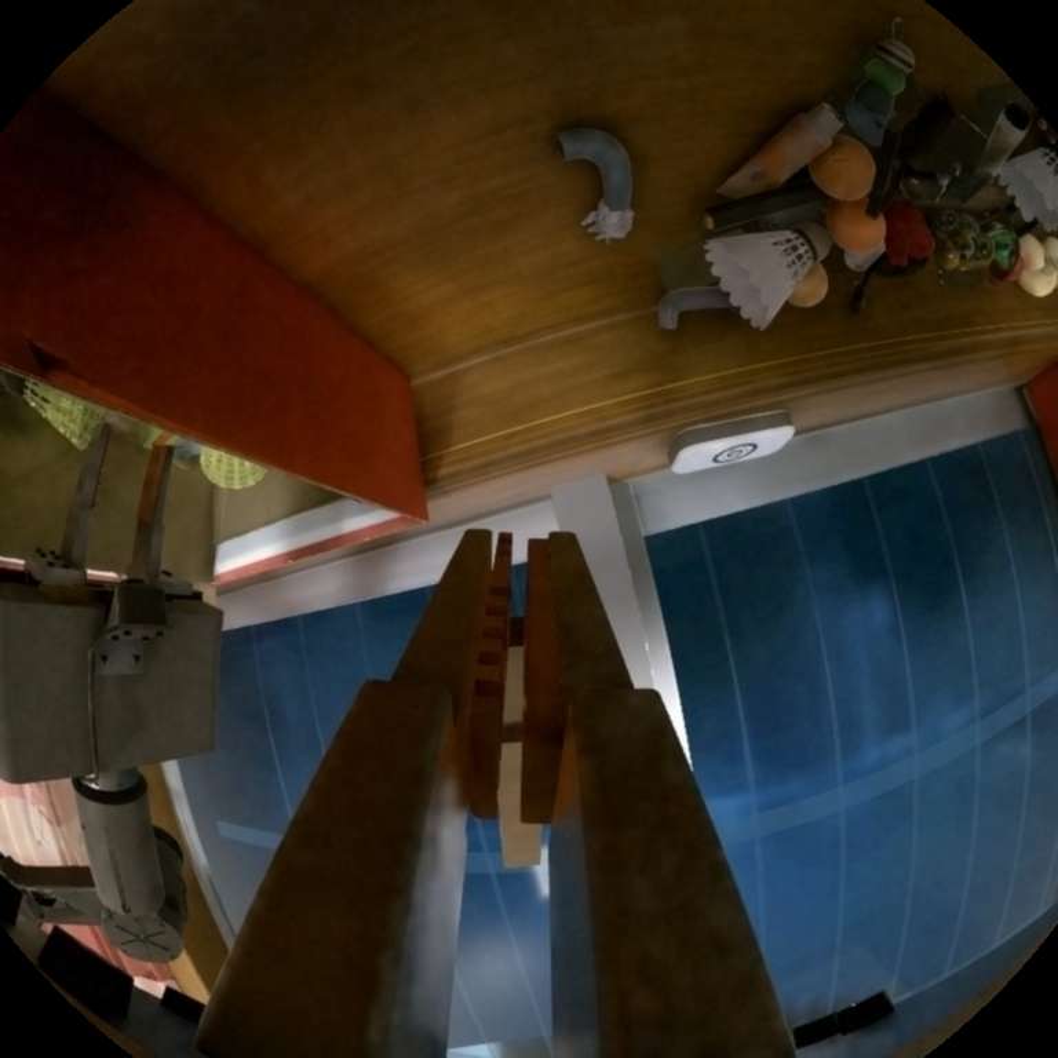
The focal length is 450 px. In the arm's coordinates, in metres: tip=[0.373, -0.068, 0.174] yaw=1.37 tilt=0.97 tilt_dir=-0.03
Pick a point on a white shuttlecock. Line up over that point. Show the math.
White shuttlecock: pixel (759, 281)
Where the gripper would land: (425, 79)
Error right in the image ~ 0.158 m
Error up in the image ~ -0.090 m
Image right, in the arm's axes = (cos(yaw), sin(yaw)) = (cos(1.37), sin(1.37)) = (0.199, 0.980)
Image up, in the arm's axes = (-sin(yaw), cos(yaw)) = (-0.980, 0.199)
Move = error right * image right + error up * image up = 0.158 * (0.199, 0.980) + (-0.090) * (-0.980, 0.199) = (0.120, 0.137) m
Target = tip + move = (0.373, -0.068) + (0.120, 0.137) = (0.493, 0.069) m
Length of the move = sqrt(0.120**2 + 0.137**2) = 0.182 m
Already lined up (within 0.02 m)? 0.182 >= 0.02, so no
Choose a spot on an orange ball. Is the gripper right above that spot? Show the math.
Orange ball: pixel (846, 175)
Where the gripper would land: (425, 79)
Error right in the image ~ 0.194 m
Error up in the image ~ -0.020 m
Image right, in the arm's axes = (cos(yaw), sin(yaw)) = (cos(1.37), sin(1.37)) = (0.199, 0.980)
Image up, in the arm's axes = (-sin(yaw), cos(yaw)) = (-0.980, 0.199)
Move = error right * image right + error up * image up = 0.194 * (0.199, 0.980) + (-0.020) * (-0.980, 0.199) = (0.058, 0.186) m
Target = tip + move = (0.373, -0.068) + (0.058, 0.186) = (0.431, 0.118) m
Length of the move = sqrt(0.058**2 + 0.186**2) = 0.195 m
Lined up (within 0.02 m)? 0.195 >= 0.02, so no
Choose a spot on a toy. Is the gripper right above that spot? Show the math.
Toy: pixel (952, 244)
Where the gripper would land: (425, 79)
Error right in the image ~ 0.329 m
Error up in the image ~ -0.043 m
Image right, in the arm's axes = (cos(yaw), sin(yaw)) = (cos(1.37), sin(1.37)) = (0.199, 0.980)
Image up, in the arm's axes = (-sin(yaw), cos(yaw)) = (-0.980, 0.199)
Move = error right * image right + error up * image up = 0.329 * (0.199, 0.980) + (-0.043) * (-0.980, 0.199) = (0.108, 0.314) m
Target = tip + move = (0.373, -0.068) + (0.108, 0.314) = (0.481, 0.246) m
Length of the move = sqrt(0.108**2 + 0.314**2) = 0.332 m
Lined up (within 0.02 m)? 0.332 >= 0.02, so no
